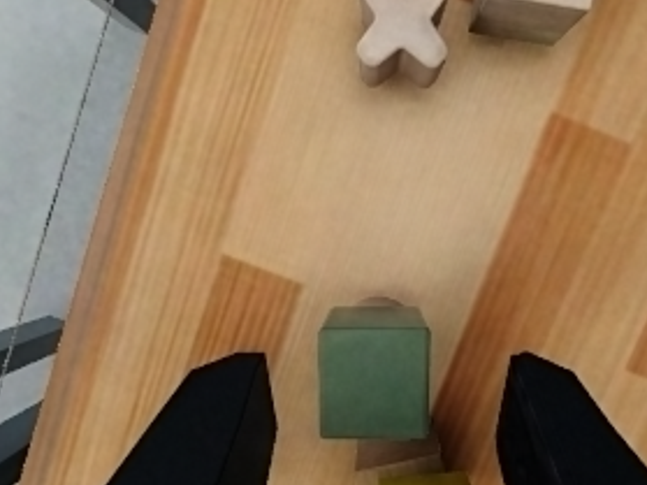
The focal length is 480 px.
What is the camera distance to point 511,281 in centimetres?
16.1

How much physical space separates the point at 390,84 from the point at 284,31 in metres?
0.038

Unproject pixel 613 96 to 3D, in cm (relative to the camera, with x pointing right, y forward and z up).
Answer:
(9.6, 15.4, 4.7)

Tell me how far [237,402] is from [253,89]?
0.392 ft

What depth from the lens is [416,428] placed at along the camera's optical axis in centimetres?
11.1

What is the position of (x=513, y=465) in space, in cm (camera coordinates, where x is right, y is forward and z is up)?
(3.3, 7.7, -3.8)

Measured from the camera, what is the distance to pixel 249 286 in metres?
0.172

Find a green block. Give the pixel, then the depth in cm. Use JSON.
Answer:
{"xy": [362, 346], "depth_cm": 11.1}

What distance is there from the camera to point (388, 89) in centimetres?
16.2

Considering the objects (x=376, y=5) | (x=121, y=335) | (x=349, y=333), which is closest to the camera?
(x=349, y=333)

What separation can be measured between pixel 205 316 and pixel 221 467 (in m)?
0.114

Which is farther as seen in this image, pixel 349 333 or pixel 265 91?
pixel 265 91

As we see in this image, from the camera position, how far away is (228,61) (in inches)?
6.62

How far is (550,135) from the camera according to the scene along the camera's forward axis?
0.157 metres

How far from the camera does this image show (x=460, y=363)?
0.540 ft

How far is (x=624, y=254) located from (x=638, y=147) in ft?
0.117

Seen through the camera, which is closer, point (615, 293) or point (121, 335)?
point (615, 293)

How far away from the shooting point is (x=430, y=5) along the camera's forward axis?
0.446 ft
